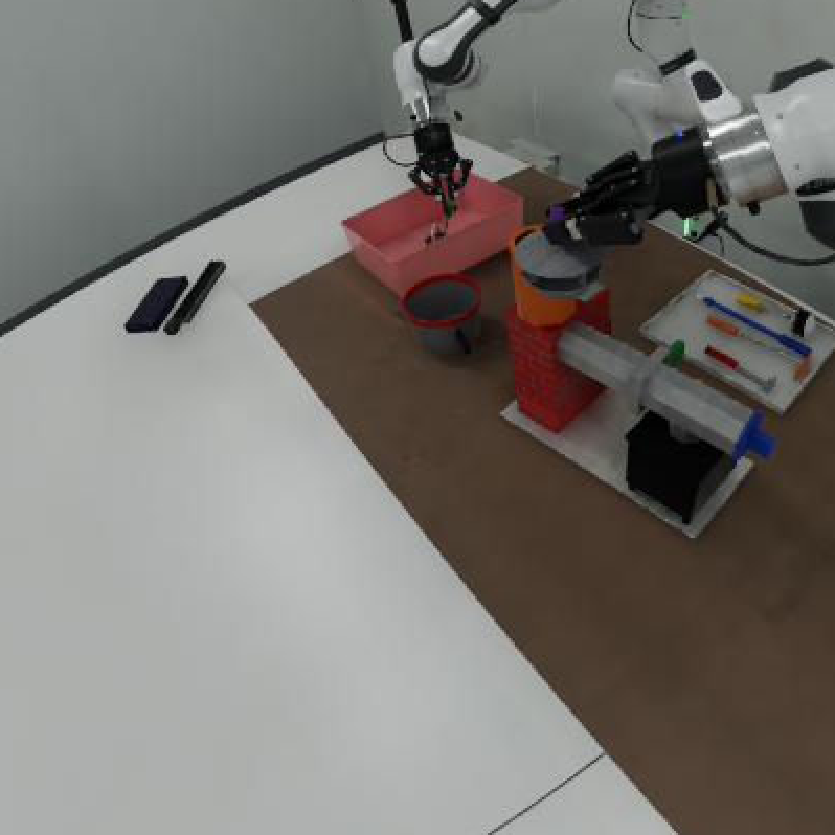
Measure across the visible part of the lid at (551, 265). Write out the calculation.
Actual size ≈ 8.5 cm
Opposite edges: (514, 258), (598, 274)
Apparent size = √((598 - 514)² + (274 - 258)²) = 86 px
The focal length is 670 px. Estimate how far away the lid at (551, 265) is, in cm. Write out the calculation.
Depth = focal length × actual size / apparent size = 670 × 8.5 / 86 = 66.2 cm
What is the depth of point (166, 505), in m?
1.04
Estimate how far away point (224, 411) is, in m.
1.18
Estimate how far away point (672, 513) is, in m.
0.84
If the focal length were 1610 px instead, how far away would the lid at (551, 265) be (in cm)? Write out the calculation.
Depth = focal length × actual size / apparent size = 1610 × 8.5 / 86 = 159.1 cm
